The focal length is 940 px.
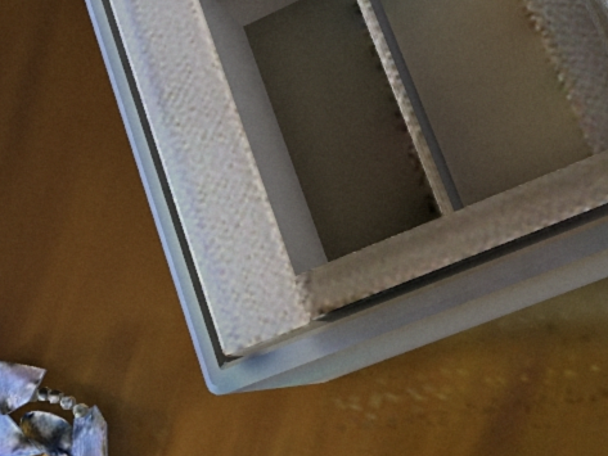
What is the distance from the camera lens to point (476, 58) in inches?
5.73

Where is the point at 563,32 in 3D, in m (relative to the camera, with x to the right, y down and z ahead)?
(0.039, -0.030, 0.142)

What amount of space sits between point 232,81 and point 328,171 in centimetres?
2.4

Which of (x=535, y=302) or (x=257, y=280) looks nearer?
(x=257, y=280)

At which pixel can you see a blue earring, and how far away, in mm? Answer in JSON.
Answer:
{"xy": [16, 446], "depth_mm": 191}

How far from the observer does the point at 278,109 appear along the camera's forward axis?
15.4 centimetres

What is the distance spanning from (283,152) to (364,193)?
0.047 ft

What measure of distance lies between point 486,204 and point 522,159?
0.079 ft

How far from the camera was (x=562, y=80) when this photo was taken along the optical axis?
0.141 meters

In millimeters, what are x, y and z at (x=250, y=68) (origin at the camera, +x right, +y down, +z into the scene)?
(-9, -26, 150)

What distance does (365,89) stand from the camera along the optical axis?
0.150m

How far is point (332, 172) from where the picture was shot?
15.0 centimetres

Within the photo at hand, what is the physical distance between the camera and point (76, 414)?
0.186 meters

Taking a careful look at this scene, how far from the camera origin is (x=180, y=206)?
13.3cm

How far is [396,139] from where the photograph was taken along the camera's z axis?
0.148m

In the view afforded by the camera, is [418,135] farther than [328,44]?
No

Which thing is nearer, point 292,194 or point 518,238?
point 518,238
